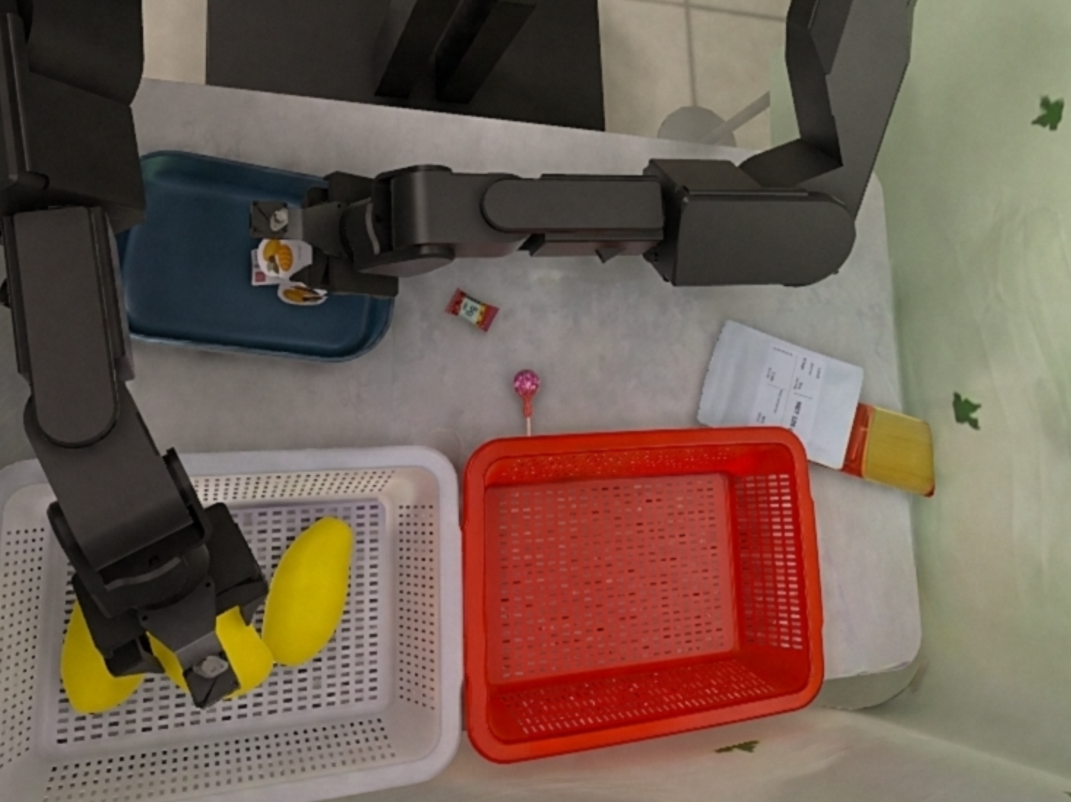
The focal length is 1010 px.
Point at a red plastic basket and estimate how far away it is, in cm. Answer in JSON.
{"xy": [782, 446], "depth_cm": 101.0}
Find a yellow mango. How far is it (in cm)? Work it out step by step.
Position in the image: (317, 582)
Endpoints: (291, 665), (324, 517)
Span in the image = √((324 − 291)² + (665 − 517)²) = 152 px
Physical span ≈ 12.1 cm
Depth = focal length × physical span / span in the image = 1010 × 12.1 / 152 = 80.4 cm
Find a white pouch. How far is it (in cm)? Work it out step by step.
Position in the image: (824, 412)
Endpoints: (708, 369), (853, 419)
Span in the image = √((853 − 708)² + (419 − 369)²) = 153 px
Physical span ≈ 18.0 cm
Depth = focal length × physical span / span in the image = 1010 × 18.0 / 153 = 118.8 cm
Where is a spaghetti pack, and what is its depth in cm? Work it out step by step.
Position in the image: (889, 433)
Endpoints: (885, 484), (905, 415)
Span in the image = √((905 − 885)² + (484 − 415)²) = 72 px
Physical span ≈ 8.5 cm
Depth = focal length × physical span / span in the image = 1010 × 8.5 / 72 = 119.2 cm
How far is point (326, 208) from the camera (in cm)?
81.9
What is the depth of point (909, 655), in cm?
114.0
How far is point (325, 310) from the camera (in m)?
0.946
